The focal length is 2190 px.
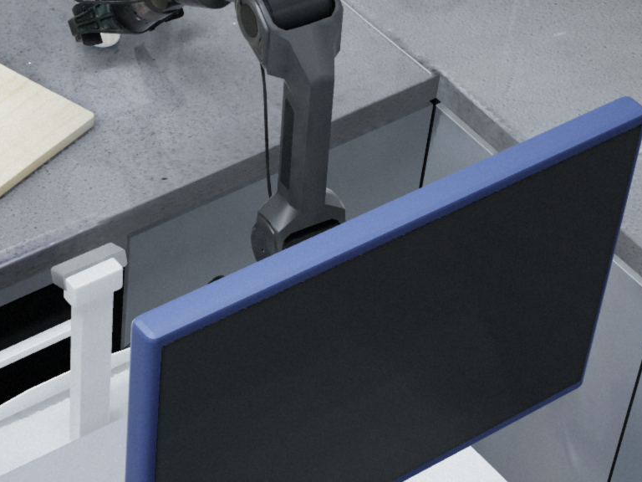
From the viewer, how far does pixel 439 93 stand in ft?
9.05

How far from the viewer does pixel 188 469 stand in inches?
66.57

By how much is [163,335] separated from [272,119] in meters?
1.10

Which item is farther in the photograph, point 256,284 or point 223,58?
point 223,58

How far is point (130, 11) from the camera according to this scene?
2576 millimetres

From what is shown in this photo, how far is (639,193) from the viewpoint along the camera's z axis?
8.564ft

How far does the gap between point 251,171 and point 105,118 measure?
18.6 cm

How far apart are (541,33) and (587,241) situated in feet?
3.25

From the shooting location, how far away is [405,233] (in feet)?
5.54

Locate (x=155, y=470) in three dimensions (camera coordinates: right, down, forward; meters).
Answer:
(-0.126, 0.174, 1.664)

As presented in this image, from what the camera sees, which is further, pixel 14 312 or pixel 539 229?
pixel 14 312

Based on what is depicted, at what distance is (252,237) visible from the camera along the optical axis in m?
2.44

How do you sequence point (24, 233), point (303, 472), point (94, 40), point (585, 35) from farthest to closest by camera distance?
1. point (585, 35)
2. point (94, 40)
3. point (24, 233)
4. point (303, 472)

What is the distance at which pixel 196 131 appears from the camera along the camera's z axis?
2614mm

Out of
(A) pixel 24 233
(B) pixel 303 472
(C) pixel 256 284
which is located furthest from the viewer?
(A) pixel 24 233

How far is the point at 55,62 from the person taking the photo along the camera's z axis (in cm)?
268.4

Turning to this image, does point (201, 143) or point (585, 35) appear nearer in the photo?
point (201, 143)

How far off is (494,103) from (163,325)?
3.944 feet

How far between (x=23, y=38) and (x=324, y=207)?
528 mm

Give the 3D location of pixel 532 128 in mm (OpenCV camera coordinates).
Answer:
(258, -137, 2680)

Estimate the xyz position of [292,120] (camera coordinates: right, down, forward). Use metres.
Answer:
(-0.031, -0.127, 2.321)

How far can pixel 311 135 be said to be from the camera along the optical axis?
2318mm

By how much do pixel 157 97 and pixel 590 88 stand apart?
21.43 inches
